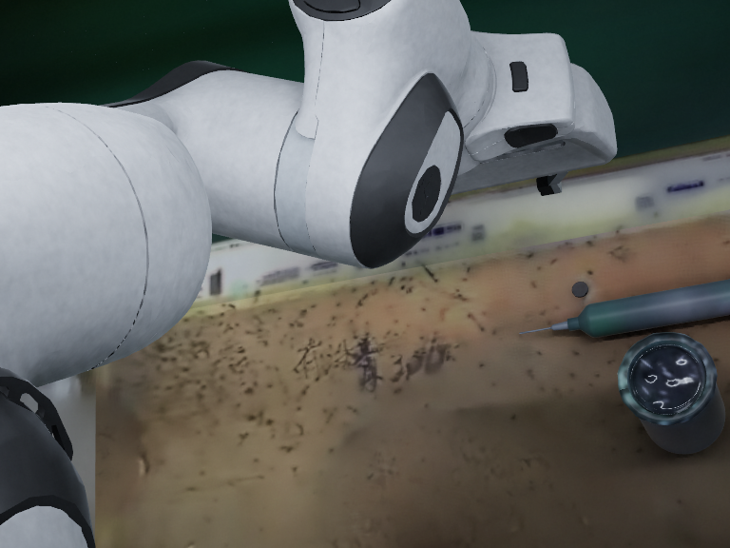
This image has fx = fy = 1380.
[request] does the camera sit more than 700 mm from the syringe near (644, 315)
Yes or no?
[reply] Yes
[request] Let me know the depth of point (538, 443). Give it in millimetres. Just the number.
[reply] 1054
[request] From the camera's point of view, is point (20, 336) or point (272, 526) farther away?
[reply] point (272, 526)
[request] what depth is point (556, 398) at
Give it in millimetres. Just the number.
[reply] 1063
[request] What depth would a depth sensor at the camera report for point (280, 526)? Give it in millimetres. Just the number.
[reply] 1100
